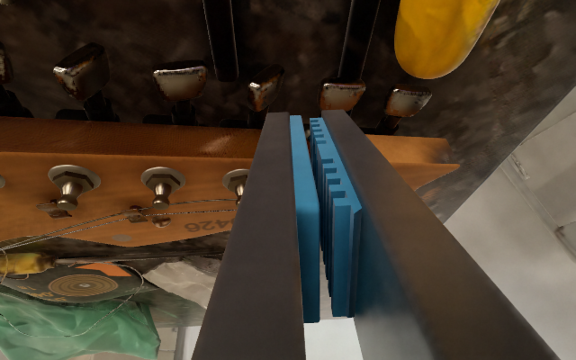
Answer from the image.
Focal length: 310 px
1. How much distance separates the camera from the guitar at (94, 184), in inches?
3.9 inches
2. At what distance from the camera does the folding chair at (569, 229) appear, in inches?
25.0 inches
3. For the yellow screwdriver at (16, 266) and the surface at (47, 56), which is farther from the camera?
The yellow screwdriver at (16, 266)
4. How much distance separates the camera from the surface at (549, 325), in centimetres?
72.1 centimetres
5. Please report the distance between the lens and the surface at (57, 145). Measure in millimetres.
90 millimetres
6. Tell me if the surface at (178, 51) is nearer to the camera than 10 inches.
Yes
